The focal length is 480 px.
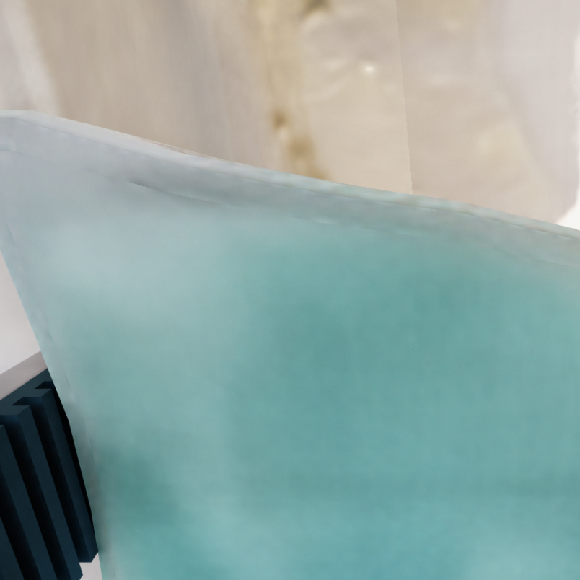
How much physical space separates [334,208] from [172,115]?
0.124m

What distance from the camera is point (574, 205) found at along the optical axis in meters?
0.204

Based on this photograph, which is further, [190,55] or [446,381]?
[190,55]

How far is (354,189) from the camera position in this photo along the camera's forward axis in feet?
0.157

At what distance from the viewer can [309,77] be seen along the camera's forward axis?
8.26 inches

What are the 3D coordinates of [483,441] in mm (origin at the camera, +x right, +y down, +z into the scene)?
(22, 17, 50)

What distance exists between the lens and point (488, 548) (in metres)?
0.054

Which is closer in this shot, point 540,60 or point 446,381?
point 446,381

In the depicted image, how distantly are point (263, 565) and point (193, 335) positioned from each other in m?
0.033

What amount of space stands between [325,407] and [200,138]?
0.140 m

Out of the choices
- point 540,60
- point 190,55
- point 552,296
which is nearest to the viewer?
point 552,296

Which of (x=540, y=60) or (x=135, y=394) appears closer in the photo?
(x=135, y=394)

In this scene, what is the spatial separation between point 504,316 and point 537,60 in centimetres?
19.3

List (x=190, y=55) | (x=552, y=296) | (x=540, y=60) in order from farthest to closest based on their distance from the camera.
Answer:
(x=540, y=60) > (x=190, y=55) > (x=552, y=296)

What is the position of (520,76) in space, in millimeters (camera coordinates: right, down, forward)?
(94, -86, 198)

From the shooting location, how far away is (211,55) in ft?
0.626

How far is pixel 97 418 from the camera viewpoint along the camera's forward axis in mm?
56

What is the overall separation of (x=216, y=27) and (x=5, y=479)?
7.20 inches

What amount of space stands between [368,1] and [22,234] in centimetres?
19.3

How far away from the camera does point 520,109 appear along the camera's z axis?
20.0 centimetres

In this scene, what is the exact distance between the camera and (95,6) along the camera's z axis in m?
0.127

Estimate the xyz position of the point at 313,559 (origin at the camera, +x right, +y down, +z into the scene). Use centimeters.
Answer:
(0.3, 3.5, 5.8)

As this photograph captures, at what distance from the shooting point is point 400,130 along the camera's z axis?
8.23 inches
